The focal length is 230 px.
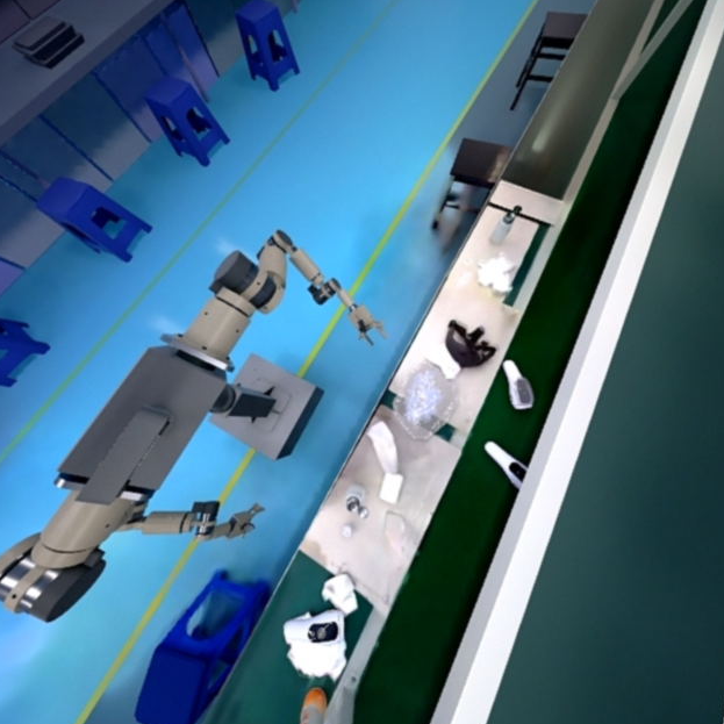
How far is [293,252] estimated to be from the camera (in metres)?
0.900

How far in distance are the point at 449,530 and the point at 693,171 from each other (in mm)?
1155

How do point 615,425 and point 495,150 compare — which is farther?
point 495,150

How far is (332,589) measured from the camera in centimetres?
78.9

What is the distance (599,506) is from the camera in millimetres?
368

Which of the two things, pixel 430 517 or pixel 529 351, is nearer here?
pixel 430 517

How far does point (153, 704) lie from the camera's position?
40.10 inches

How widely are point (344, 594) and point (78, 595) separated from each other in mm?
685

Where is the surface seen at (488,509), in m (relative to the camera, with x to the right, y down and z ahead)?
(0.453, 0.528, 0.834)

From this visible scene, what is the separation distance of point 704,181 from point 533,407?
2.321ft

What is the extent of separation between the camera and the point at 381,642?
0.766 metres

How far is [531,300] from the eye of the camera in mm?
1016

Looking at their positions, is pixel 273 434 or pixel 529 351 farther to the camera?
pixel 273 434

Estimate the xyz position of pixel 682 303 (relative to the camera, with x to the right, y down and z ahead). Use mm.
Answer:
(613, -112, 437)

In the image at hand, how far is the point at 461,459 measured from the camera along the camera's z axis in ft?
2.890

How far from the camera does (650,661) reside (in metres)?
0.320

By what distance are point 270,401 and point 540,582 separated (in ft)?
4.295
